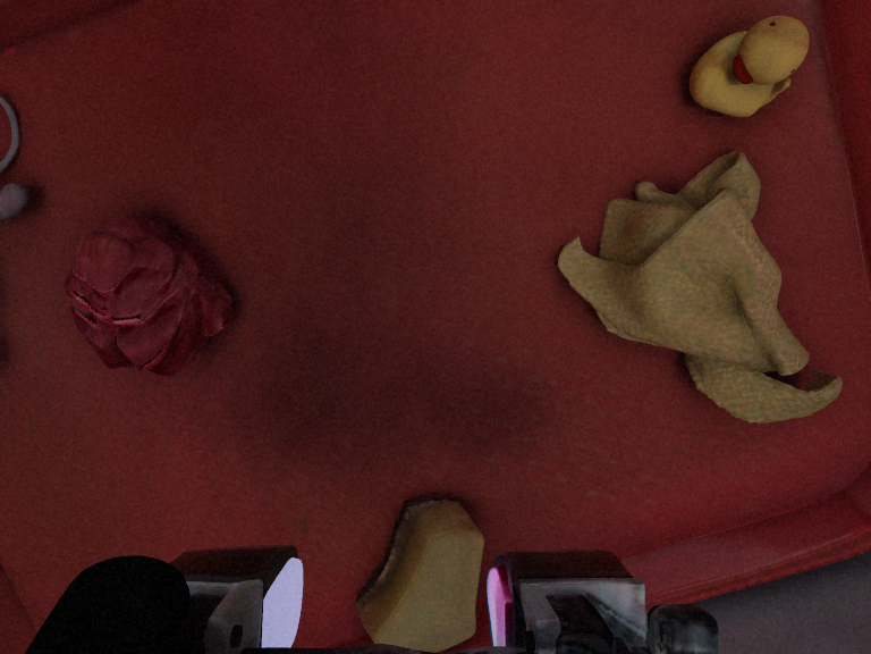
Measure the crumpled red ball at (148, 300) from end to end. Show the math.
Real size ~ 5.4 cm
Edges: (92, 229), (196, 359)
Apparent size = sqrt((196 - 92)**2 + (359 - 229)**2) = 166 px
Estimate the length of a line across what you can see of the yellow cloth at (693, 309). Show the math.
Real size ~ 9.2 cm
Edges: (641, 181), (738, 417)
Apparent size = sqrt((738 - 641)**2 + (417 - 181)**2) = 255 px
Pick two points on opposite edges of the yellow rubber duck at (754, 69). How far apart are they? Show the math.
Real size ~ 2.7 cm
Edges: (728, 35), (775, 97)
Apparent size = sqrt((775 - 728)**2 + (97 - 35)**2) = 78 px
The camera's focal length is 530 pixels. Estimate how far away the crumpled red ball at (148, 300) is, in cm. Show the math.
Distance from the camera = focal length * real size / apparent size = 530 * 5.4 / 166 = 17.2 cm
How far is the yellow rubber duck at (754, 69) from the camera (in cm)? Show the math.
Distance from the camera = focal length * real size / apparent size = 530 * 2.7 / 78 = 18.3 cm
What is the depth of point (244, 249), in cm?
20.5
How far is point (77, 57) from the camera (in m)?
0.192
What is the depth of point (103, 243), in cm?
16.7
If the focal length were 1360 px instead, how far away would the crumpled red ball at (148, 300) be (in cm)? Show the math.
Distance from the camera = focal length * real size / apparent size = 1360 * 5.4 / 166 = 44.2 cm
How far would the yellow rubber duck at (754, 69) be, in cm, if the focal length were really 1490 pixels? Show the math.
Distance from the camera = focal length * real size / apparent size = 1490 * 2.7 / 78 = 51.6 cm
